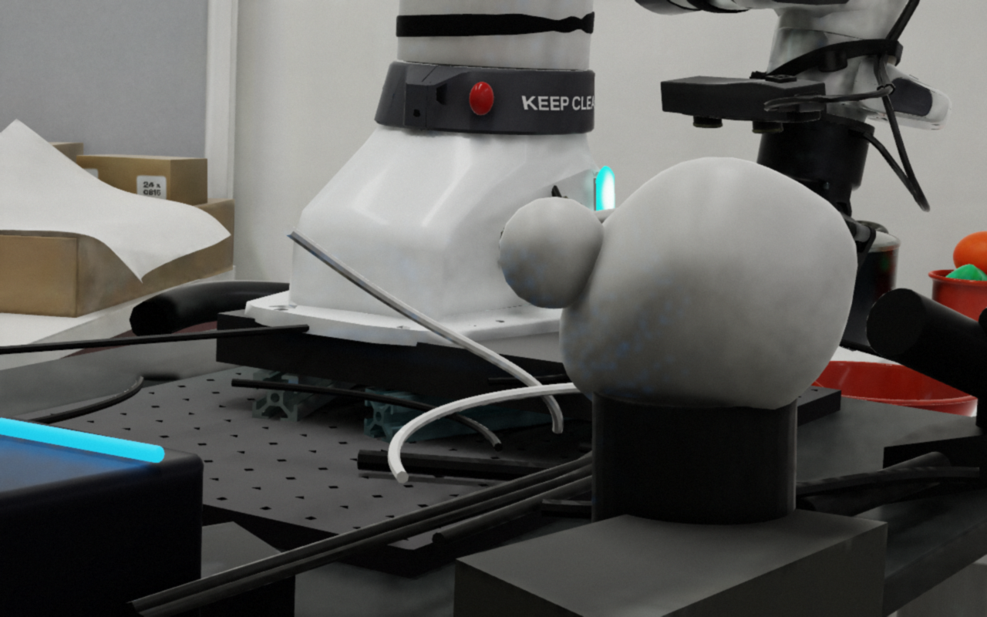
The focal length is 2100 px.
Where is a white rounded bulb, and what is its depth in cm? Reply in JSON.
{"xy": [649, 295], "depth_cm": 76.3}
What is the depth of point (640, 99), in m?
2.46
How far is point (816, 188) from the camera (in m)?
1.46
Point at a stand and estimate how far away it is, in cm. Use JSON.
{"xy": [726, 469], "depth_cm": 78.7}
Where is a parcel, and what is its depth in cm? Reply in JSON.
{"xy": [90, 265], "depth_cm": 209.2}
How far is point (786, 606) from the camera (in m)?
0.74
